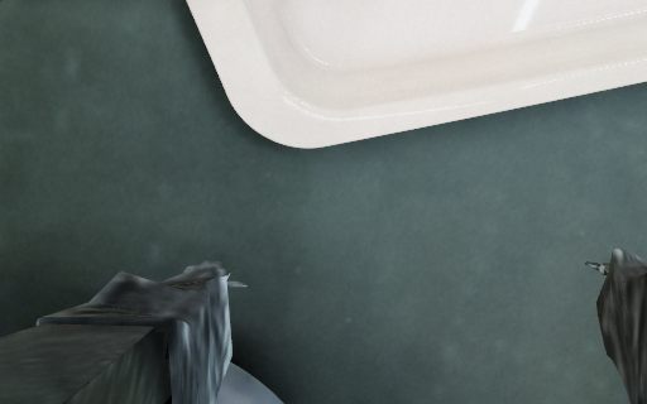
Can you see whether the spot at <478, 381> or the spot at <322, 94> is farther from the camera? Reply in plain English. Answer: Between the spot at <478, 381> and the spot at <322, 94>, the greater distance from the camera belongs to the spot at <478, 381>.
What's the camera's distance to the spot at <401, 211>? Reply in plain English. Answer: The estimated depth of the spot at <401, 211> from the camera is 199 millimeters.
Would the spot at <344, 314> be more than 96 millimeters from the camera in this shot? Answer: Yes.
